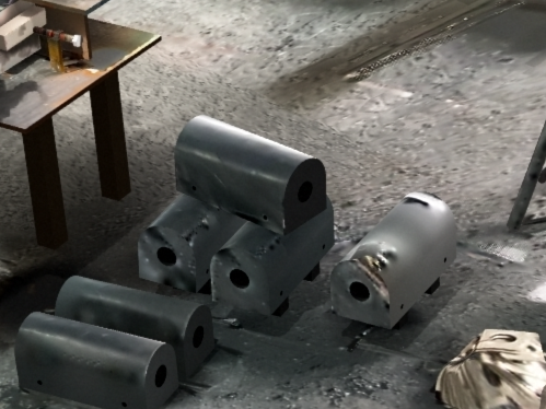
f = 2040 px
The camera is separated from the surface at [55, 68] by 447 centimetres.
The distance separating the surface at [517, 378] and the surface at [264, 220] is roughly 63 centimetres.
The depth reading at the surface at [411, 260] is 423 centimetres.
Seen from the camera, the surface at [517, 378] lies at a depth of 405 centimetres.
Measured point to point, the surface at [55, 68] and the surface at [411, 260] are 90 centimetres apart.
